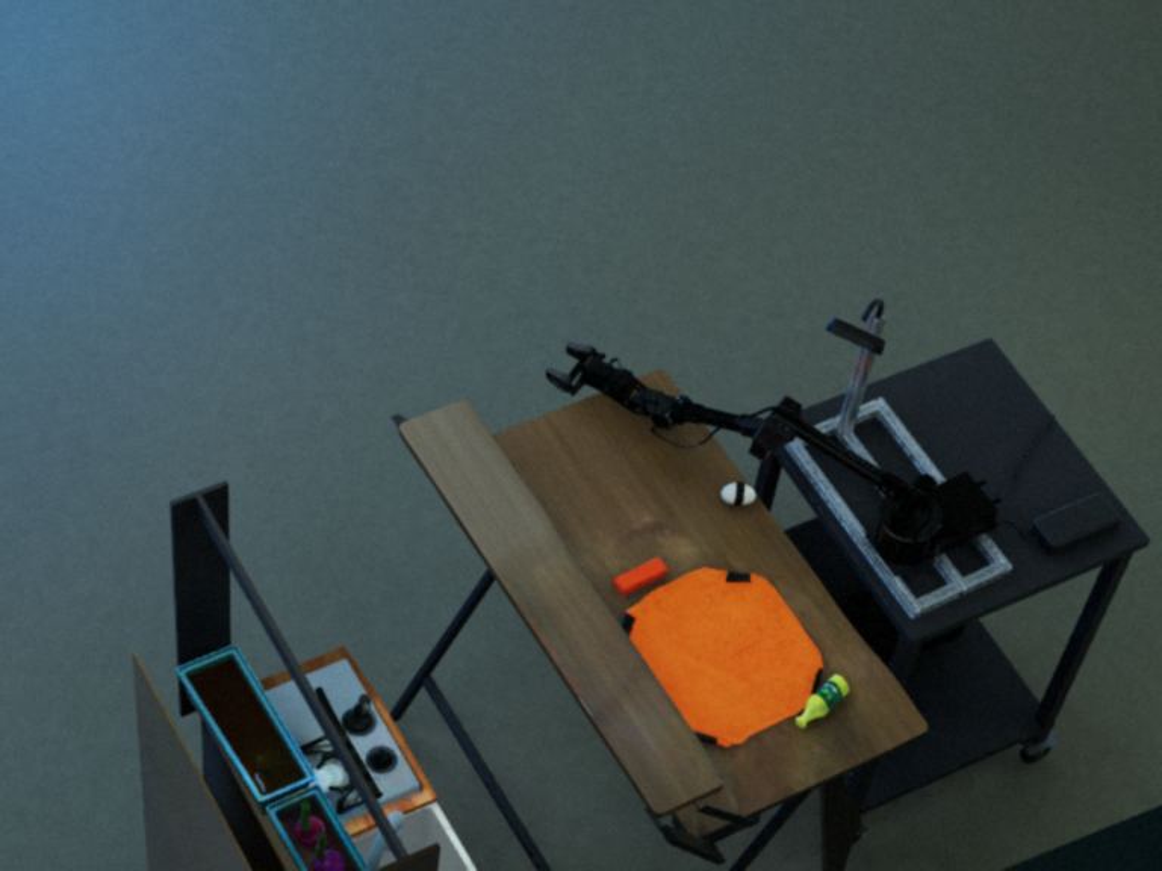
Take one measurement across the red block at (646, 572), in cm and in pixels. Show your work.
True size ~ 8.9 cm
Opposite edges: (615, 588), (664, 564)
Size in the image = sqrt((664 - 615)**2 + (588 - 564)**2) = 55 px
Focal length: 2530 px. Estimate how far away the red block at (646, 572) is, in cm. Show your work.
Distance from the camera = focal length * true size / size in the image = 2530 * 8.9 / 55 = 409.4 cm
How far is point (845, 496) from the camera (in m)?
4.126
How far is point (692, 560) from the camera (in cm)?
403.7
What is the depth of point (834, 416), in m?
4.227
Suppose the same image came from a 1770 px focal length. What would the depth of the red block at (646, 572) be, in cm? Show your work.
Distance from the camera = focal length * true size / size in the image = 1770 * 8.9 / 55 = 286.4 cm
